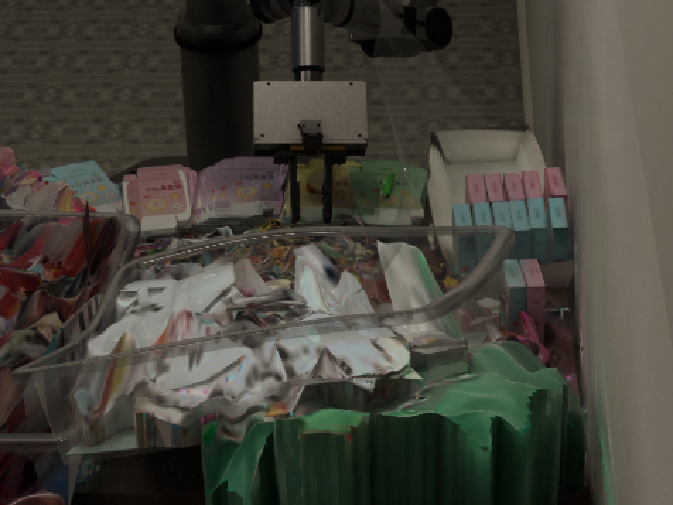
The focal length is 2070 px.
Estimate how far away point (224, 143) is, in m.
3.434
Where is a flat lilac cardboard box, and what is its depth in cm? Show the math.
Position in the image: (245, 193)
Edge pixels: (216, 185), (279, 185)
Size in the image = 279 − 216 = 63 px
True size ≈ 8.3 cm
Distance = focal length × true size / size in the image = 2070 × 8.3 / 63 = 272.7 cm
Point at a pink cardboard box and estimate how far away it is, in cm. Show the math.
Position in the image: (161, 204)
Edge pixels: (124, 201), (187, 193)
Size in the image = √((187 − 124)² + (201 − 193)²) = 64 px
True size ≈ 8.3 cm
Distance = focal length × true size / size in the image = 2070 × 8.3 / 64 = 268.5 cm
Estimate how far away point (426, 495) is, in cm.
199.9
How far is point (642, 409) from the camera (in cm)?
161.9
